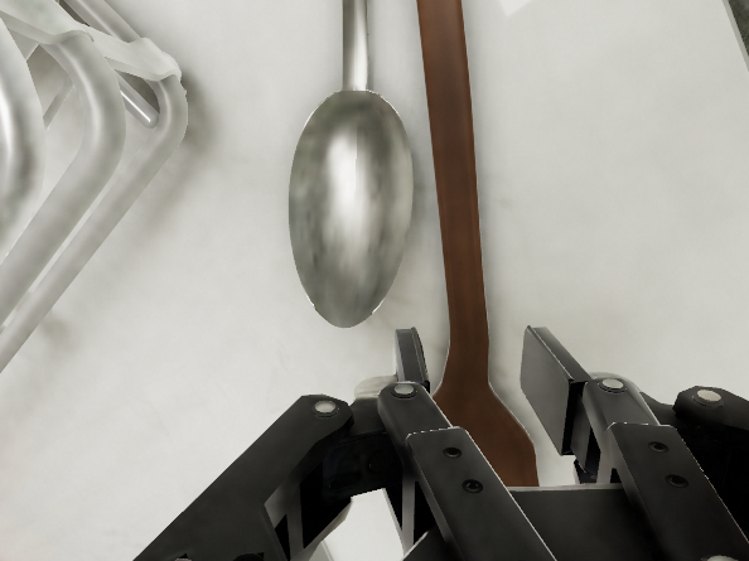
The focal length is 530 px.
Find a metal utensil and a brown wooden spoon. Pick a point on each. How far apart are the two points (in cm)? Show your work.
Metal utensil: at (334, 252), depth ≈ 20.9 cm
Brown wooden spoon: at (435, 10), depth ≈ 17.4 cm
Gap in the image plane ≈ 8.3 cm
Depth gap = 20.9 - 17.4 = 3.5 cm
Straight-line distance = √(gap in the image plane² + depth gap²) = √(8.3² + 3.5²) = 9.0 cm
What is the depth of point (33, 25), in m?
0.117
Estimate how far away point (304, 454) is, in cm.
10.2
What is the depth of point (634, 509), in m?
0.086
